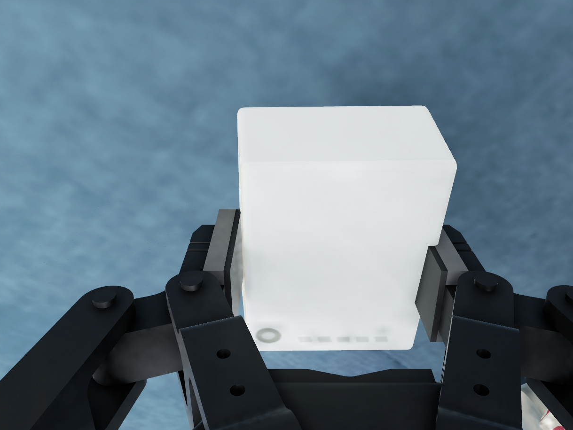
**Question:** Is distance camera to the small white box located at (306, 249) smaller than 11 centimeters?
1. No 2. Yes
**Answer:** 1

